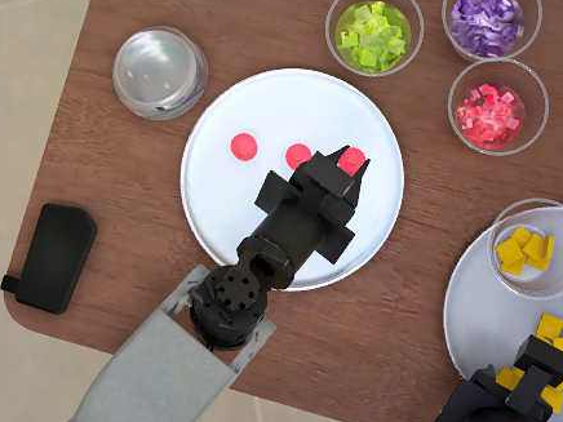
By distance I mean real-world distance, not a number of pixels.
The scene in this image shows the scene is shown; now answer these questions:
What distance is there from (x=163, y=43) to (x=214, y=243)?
22.6cm

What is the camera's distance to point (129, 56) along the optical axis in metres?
1.047

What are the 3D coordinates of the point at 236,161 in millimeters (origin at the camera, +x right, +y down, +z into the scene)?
(-48, -53, 1038)

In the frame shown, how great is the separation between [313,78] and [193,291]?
11.71 inches

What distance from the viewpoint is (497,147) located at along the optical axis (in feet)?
3.294

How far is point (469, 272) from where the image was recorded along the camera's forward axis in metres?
1.012

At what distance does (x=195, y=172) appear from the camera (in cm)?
104.0

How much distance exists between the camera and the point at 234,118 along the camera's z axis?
104.2 centimetres

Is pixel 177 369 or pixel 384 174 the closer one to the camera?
pixel 177 369

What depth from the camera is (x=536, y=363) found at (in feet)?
2.742

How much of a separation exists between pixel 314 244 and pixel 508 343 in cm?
24.8

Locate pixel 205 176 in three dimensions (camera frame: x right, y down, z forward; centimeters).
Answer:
(-8.2, -3.8, 103.9)

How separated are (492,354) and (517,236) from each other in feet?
0.412

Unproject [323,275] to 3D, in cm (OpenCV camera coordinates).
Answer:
(4.5, 6.9, 102.1)

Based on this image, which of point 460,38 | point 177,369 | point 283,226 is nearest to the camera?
point 177,369

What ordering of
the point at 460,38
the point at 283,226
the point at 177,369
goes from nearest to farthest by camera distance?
the point at 177,369
the point at 283,226
the point at 460,38

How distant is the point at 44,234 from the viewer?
1.034 meters

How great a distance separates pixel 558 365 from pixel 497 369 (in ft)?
0.564

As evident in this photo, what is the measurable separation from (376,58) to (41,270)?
0.422 metres

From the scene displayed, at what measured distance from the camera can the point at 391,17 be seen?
0.998m

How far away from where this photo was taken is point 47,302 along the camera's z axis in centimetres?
103.3

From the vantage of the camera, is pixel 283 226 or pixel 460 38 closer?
pixel 283 226

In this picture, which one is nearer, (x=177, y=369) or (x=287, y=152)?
(x=177, y=369)
